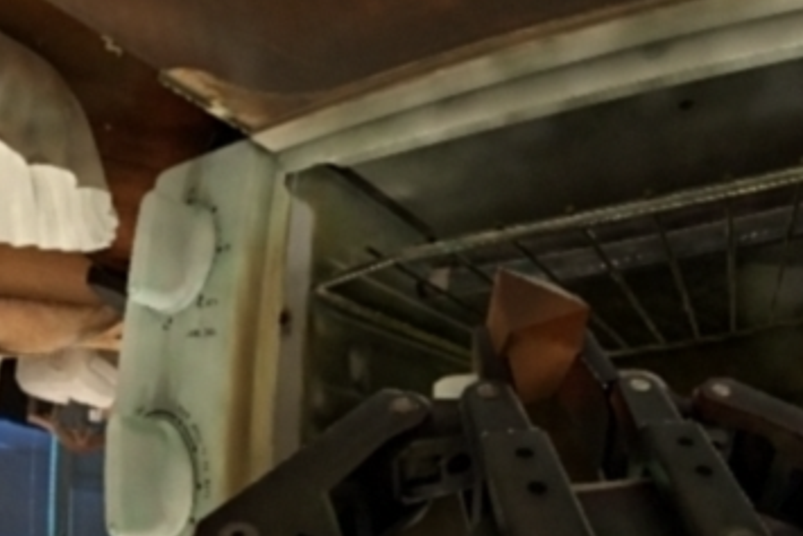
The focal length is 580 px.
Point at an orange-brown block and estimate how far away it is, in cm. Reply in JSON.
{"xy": [541, 362], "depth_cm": 14.9}
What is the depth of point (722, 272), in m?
0.312
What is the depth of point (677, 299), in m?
0.319
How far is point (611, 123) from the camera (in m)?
0.191
